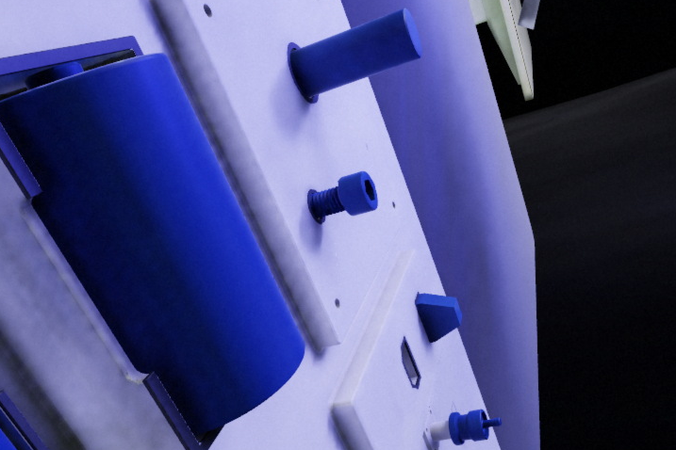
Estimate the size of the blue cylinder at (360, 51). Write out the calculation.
Physical size ≈ 4.3 cm
Edges: (294, 76), (417, 31)
Size in pixels = √((417 - 294)² + (76 - 31)²) = 131 px
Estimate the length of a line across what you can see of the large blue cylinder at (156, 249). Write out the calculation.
Physical size ≈ 6.1 cm
Edges: (67, 63), (237, 418)
Size in pixels = √((237 - 67)² + (418 - 63)²) = 394 px
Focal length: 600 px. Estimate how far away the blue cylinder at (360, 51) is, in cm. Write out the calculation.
Depth = focal length · physical size / size in pixels = 600 · 4.3 / 131 = 19.7 cm
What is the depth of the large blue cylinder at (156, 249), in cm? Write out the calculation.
Depth = focal length · physical size / size in pixels = 600 · 6.1 / 394 = 9.3 cm
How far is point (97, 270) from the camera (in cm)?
8.7
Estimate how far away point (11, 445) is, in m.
0.077
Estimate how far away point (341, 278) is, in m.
0.198
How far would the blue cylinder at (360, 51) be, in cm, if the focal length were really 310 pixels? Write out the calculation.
Depth = focal length · physical size / size in pixels = 310 · 4.3 / 131 = 10.2 cm
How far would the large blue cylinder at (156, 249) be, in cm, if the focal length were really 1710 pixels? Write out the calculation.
Depth = focal length · physical size / size in pixels = 1710 · 6.1 / 394 = 26.5 cm
